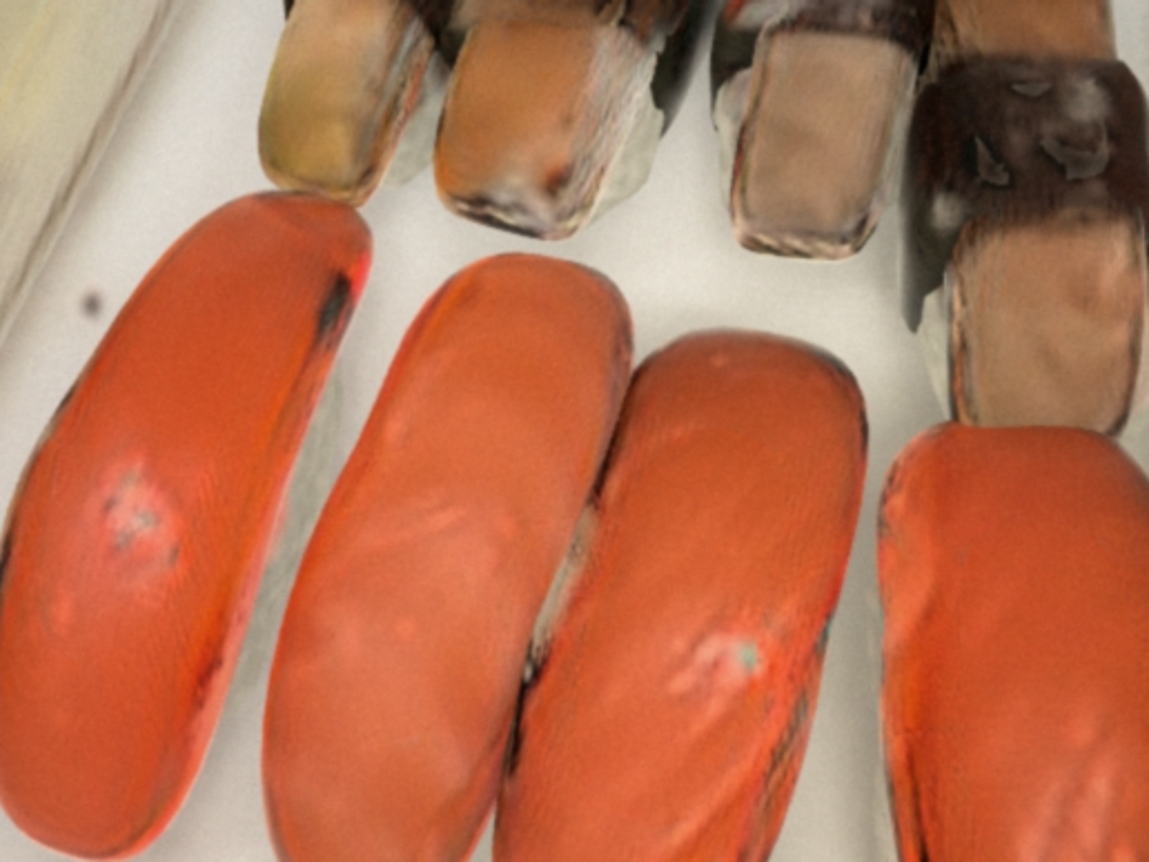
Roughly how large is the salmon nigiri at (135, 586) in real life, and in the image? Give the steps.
Physical span ≈ 6.8 cm
Edges: (38, 845), (285, 189)
Apparent span = sqrt((285 - 38)^2 + (845 - 189)^2) = 701 px
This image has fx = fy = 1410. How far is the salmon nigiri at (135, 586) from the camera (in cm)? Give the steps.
Depth = focal length * physical span / apparent span = 1410 * 6.8 / 701 = 13.7 cm
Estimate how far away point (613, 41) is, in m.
0.150
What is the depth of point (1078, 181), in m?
0.133
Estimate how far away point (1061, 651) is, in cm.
11.3
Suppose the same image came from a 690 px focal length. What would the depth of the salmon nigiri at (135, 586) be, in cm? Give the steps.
Depth = focal length * physical span / apparent span = 690 * 6.8 / 701 = 6.7 cm
